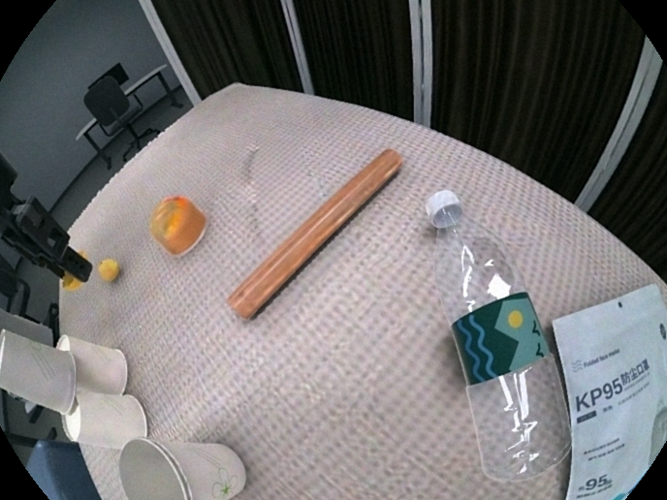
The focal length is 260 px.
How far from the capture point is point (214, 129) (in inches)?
19.18

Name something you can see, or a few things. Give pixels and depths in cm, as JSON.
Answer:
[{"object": "brown wooden stick", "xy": [387, 168], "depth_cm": 27.0}, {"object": "white paper cup", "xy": [209, 470], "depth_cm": 11.8}, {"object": "clear plastic water bottle", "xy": [481, 320], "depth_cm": 13.7}]

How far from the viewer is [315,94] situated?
86.5 centimetres

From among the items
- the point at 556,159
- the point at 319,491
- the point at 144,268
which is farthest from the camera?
the point at 556,159

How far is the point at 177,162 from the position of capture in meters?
0.448

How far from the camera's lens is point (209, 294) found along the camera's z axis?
0.258 meters

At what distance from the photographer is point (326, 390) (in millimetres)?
187

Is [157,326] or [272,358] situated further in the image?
[157,326]

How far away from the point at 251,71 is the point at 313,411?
0.944 meters

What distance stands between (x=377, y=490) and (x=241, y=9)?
1.054m

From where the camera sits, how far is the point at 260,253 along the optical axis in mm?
273

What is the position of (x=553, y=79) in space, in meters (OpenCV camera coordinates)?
(0.439, -0.346, 0.310)

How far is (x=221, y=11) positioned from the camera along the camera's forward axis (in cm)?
51.0

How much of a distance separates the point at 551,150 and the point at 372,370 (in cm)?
63.7

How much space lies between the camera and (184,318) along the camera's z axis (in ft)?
0.815

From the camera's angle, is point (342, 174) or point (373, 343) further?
point (342, 174)

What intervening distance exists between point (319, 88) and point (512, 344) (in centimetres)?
96.7

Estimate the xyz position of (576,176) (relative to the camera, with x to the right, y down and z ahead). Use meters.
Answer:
(0.608, -0.187, 0.434)
